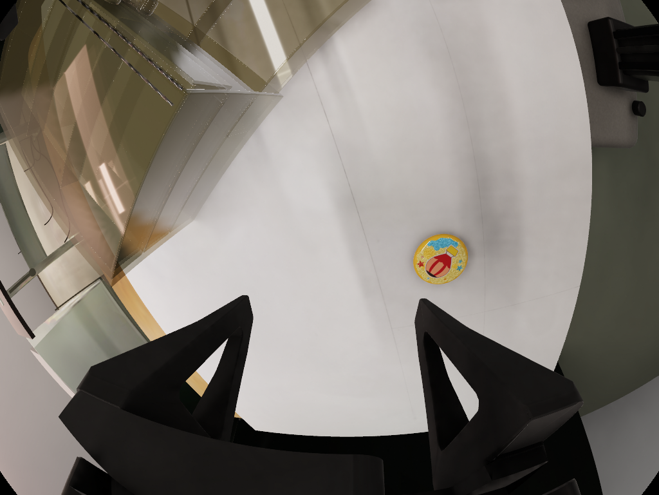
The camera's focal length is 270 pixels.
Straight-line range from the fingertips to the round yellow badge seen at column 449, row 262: twelve centimetres.
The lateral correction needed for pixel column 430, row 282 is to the right.
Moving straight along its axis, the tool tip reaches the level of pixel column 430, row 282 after eight centimetres.
